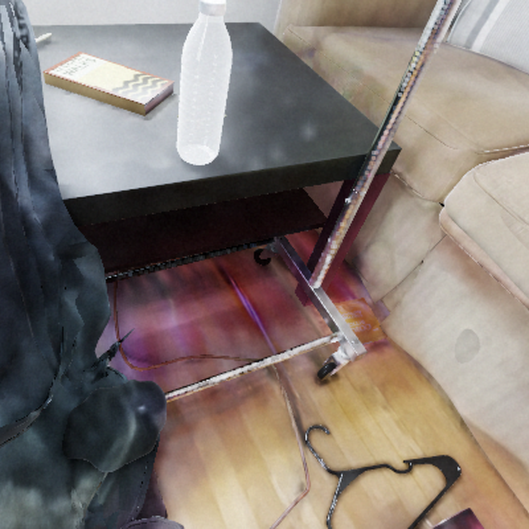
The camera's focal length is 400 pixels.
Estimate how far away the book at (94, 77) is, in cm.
67.1
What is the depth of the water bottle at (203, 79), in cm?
48.4
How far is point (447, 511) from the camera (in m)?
0.731
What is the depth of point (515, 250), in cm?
60.9
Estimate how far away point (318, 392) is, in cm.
85.3
